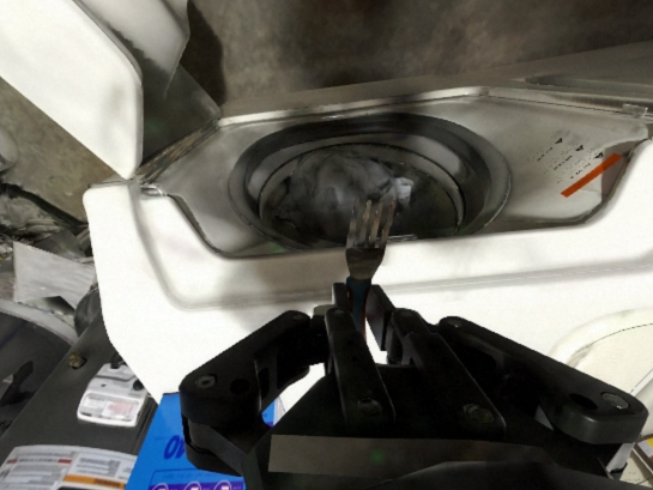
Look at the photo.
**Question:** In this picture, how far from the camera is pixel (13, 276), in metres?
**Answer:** 0.784 m

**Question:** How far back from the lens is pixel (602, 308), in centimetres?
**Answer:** 32.7 cm

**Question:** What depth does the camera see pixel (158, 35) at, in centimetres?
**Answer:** 32.1 cm

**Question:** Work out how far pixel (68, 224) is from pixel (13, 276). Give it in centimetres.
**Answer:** 44.6 cm

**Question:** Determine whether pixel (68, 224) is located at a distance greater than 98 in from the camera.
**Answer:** No

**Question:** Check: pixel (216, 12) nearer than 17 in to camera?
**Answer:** No

